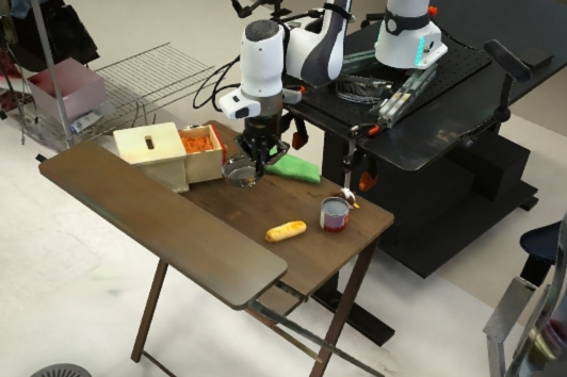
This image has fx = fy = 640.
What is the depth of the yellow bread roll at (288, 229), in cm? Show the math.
True size ≈ 10.0 cm
Edges: (265, 237), (305, 224)
Size in pixels = √((305 - 265)² + (237 - 224)²) = 42 px
Depth = focal length × true size / size in pixels = 640 × 10.0 / 42 = 152.4 cm
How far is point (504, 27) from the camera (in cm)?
216.1
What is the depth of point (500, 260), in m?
2.470
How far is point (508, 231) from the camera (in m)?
2.595
